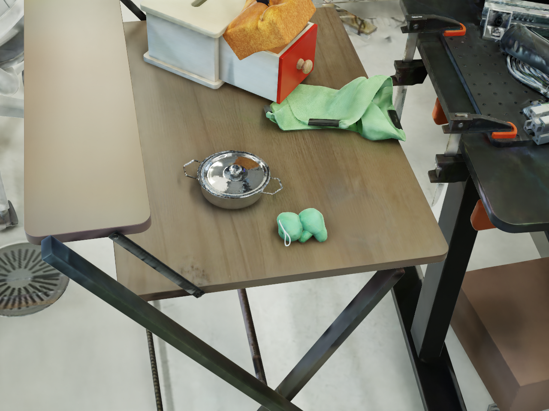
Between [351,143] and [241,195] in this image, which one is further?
[351,143]

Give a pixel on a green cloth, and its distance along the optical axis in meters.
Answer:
(345, 102), 1.319 meters

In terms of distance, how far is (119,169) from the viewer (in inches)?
41.31

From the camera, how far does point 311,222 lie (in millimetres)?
1135

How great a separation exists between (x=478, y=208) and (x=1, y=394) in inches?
41.75

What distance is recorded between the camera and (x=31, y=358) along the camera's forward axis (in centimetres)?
182.6

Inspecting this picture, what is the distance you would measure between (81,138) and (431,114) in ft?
5.295

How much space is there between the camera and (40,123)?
3.631 feet

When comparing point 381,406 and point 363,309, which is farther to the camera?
point 381,406

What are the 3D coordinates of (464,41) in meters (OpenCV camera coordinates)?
(0.316, -0.273, 1.405)

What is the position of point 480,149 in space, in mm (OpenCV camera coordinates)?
(299, -81, 1225)

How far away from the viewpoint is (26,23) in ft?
4.163

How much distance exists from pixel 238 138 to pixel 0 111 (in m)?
1.100

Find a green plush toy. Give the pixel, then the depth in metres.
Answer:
[292,227], 1.131 metres

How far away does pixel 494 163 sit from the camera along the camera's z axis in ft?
3.951

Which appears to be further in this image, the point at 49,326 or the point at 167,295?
the point at 49,326

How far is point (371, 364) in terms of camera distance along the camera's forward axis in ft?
6.136

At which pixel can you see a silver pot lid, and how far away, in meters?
(249, 173), 1.193 meters

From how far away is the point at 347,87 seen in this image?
1.330m

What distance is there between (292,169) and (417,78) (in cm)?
35.4
